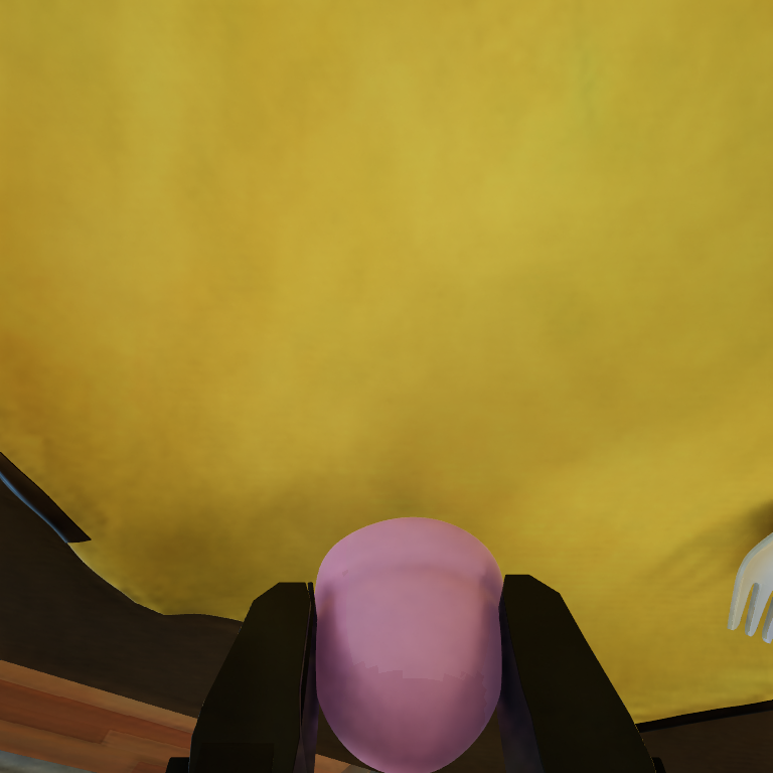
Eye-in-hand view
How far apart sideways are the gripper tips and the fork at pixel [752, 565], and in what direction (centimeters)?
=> The off-center distance of the fork at pixel [752, 565] from the gripper centerline is 8.9 cm to the right.
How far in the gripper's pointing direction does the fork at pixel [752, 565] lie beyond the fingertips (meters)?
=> Projected onto the approach axis, the distance from the fingertips to the fork at pixel [752, 565] comes to 0.020 m.
